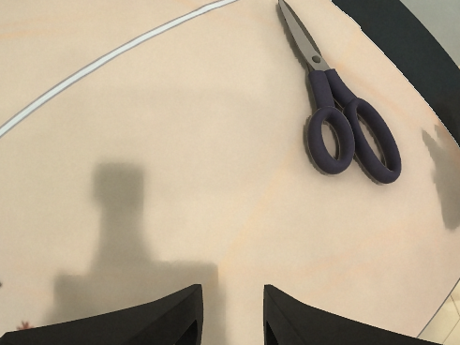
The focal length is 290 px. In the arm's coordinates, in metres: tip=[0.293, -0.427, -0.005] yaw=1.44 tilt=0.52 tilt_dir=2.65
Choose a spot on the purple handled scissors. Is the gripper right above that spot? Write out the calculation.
Purple handled scissors: pixel (350, 127)
Going straight down, the gripper lands at: (213, 287)
Offset right in the image ~ 0.096 m
Offset up in the image ~ 0.111 m
Image right, in the arm's axes = (cos(yaw), sin(yaw)) = (cos(1.44), sin(1.44)) = (0.130, 0.991)
Image up, in the arm's axes = (-sin(yaw), cos(yaw)) = (-0.991, 0.130)
Move = offset right * image right + offset up * image up = 0.096 * (0.130, 0.991) + 0.111 * (-0.991, 0.130) = (-0.098, 0.110) m
Goal = tip + move = (0.293, -0.427) + (-0.098, 0.110) = (0.195, -0.317) m
Distance to move = sqrt((-0.098)**2 + 0.110**2) = 0.147 m
Lined up (within 0.02 m)? 0.147 >= 0.02, so no
